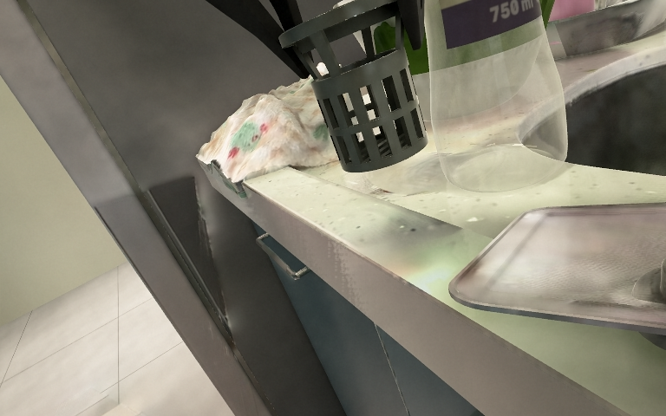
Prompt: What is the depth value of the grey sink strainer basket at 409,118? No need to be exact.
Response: 16 cm.

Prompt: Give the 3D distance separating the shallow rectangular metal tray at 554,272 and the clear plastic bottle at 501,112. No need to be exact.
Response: 11 cm.

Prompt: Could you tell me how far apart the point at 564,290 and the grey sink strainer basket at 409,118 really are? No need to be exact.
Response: 9 cm.

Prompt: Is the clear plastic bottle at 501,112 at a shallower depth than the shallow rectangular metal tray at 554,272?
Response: No.

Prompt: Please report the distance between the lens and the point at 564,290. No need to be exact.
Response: 11 cm.

